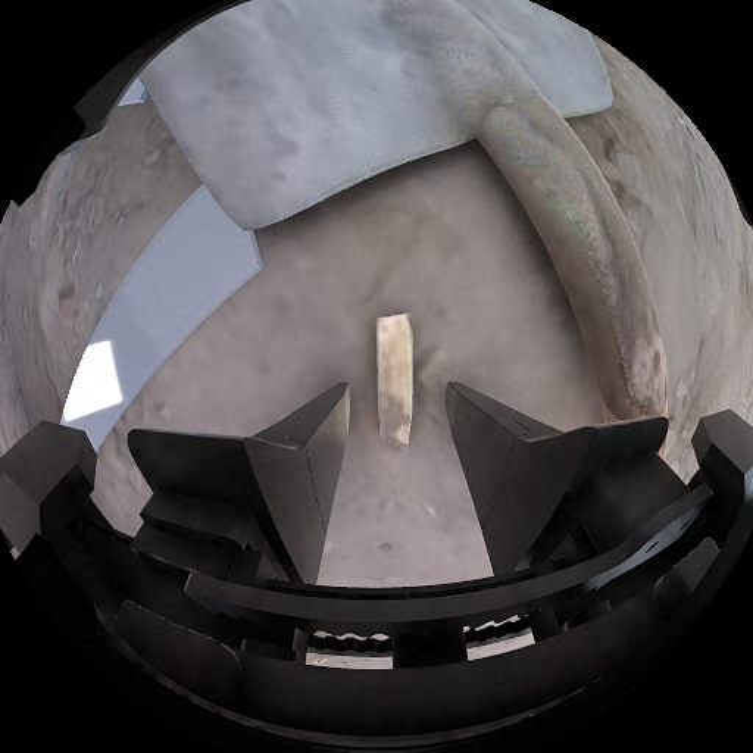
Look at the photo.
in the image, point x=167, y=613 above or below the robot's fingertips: below
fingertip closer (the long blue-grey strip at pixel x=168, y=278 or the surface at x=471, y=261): the surface at x=471, y=261
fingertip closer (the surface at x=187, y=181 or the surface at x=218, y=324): the surface at x=218, y=324
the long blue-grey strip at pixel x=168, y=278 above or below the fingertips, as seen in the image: above
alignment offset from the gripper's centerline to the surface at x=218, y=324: 7.6 cm to the left; 2.9 cm up
